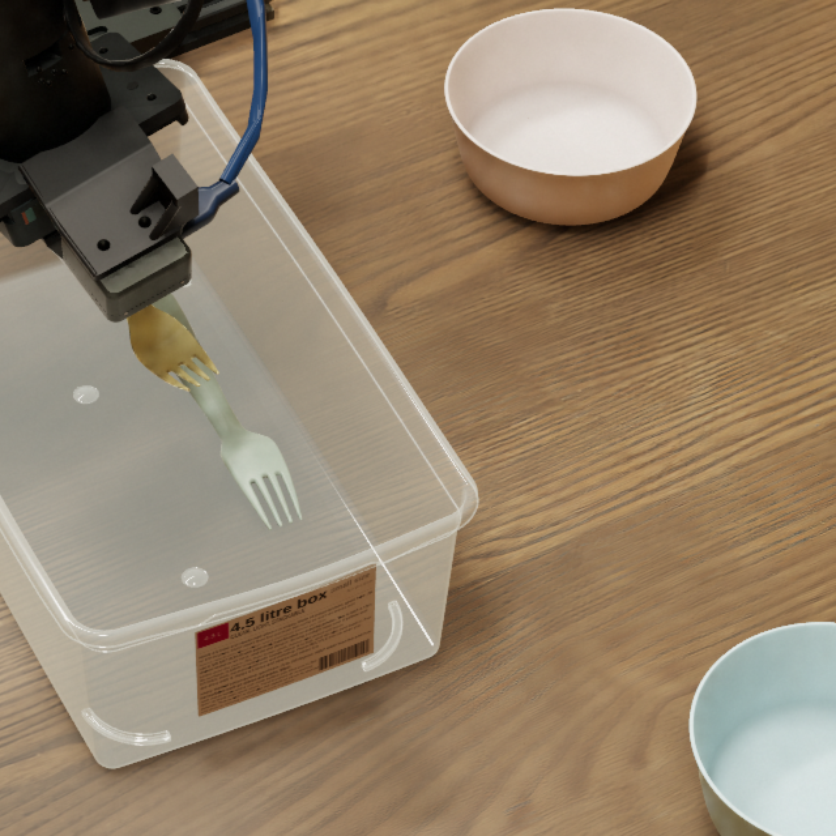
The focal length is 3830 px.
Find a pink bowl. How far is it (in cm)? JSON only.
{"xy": [630, 107], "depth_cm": 185.1}
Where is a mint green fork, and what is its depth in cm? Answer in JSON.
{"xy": [247, 461], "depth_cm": 168.3}
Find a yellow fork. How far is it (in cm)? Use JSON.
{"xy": [173, 340], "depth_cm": 165.4}
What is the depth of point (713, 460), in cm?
170.0
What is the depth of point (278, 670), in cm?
157.3
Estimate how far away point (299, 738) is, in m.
1.595
